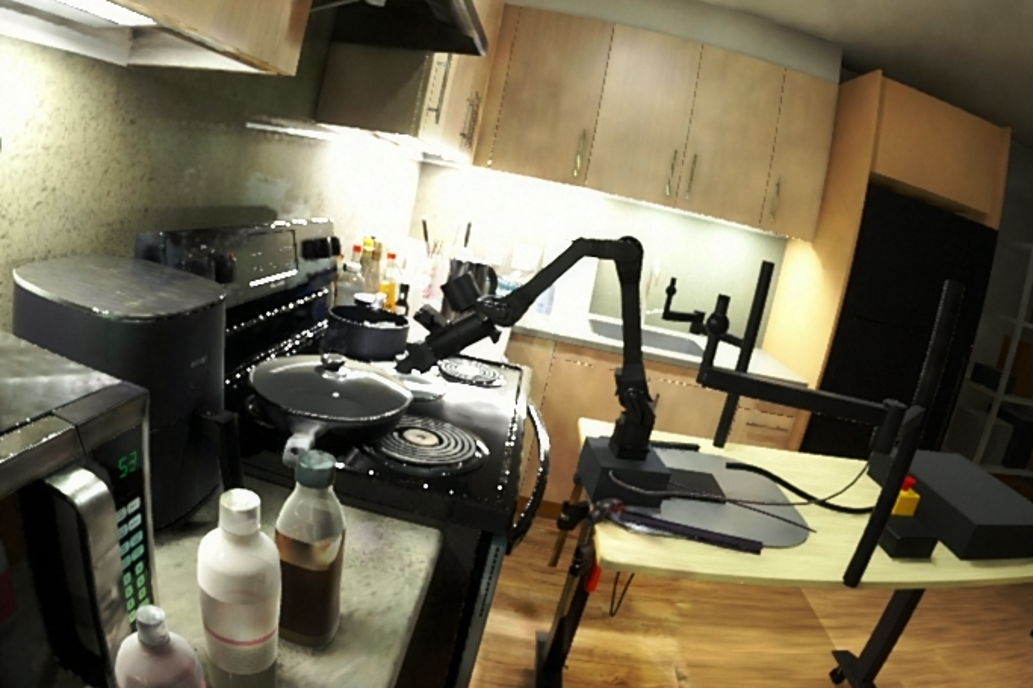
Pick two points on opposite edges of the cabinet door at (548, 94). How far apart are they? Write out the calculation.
Physical span ~ 41.7 cm
Edge pixels: (505, 86), (598, 105)
Span in the image = sqrt((598 - 505)**2 + (105 - 86)**2) = 95 px
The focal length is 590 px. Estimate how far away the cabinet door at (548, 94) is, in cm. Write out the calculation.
Depth = focal length * physical span / span in the image = 590 * 41.7 / 95 = 259.0 cm
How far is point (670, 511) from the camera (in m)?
1.031
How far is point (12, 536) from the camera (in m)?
0.262
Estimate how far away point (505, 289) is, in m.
2.605
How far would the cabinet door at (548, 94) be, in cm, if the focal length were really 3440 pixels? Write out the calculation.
Depth = focal length * physical span / span in the image = 3440 * 41.7 / 95 = 1510.0 cm
